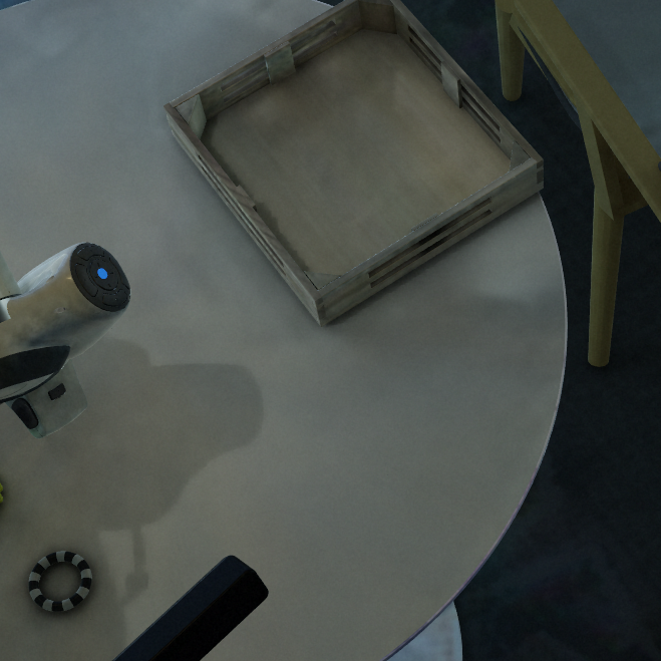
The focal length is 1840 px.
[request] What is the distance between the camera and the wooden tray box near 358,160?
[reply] 1.96 metres
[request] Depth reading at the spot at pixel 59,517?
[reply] 1.80 metres
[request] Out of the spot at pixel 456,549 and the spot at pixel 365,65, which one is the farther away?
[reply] the spot at pixel 365,65
